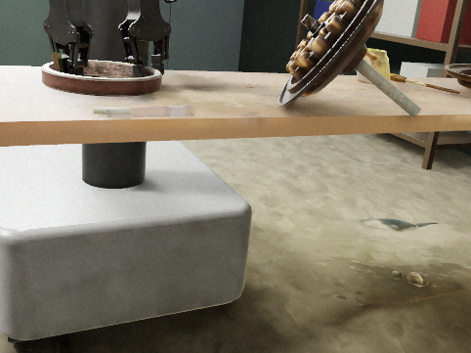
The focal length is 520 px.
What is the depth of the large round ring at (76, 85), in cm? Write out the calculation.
Physical span ~ 15.7 cm
Edges: (42, 78), (161, 78)
Span in pixels = 161 - 42 = 119 px
Distance from the camera = focal length * physical span / span in pixels = 520 * 15.7 / 119 = 68.6 cm
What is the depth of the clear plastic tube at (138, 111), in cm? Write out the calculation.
Physical span ~ 10.1 cm
Edges: (106, 112), (195, 110)
Span in pixels = sqrt((195 - 106)**2 + (112 - 110)**2) = 89 px
Distance from the camera = focal length * physical span / span in pixels = 520 * 10.1 / 89 = 59.0 cm
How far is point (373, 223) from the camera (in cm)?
164.1
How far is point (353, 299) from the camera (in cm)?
122.5
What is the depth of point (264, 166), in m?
2.101
